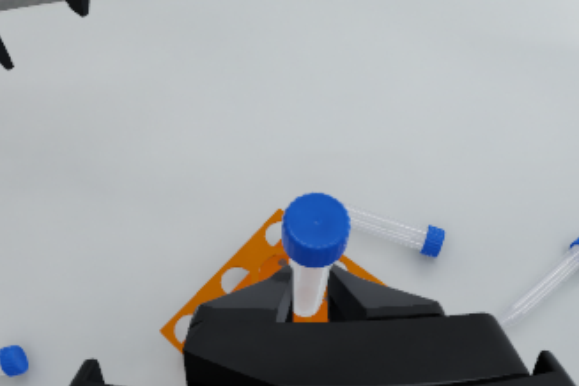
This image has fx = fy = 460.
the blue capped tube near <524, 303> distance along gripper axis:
0.081 metres
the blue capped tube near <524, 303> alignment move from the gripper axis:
0.150 metres to the right, 0.079 metres down
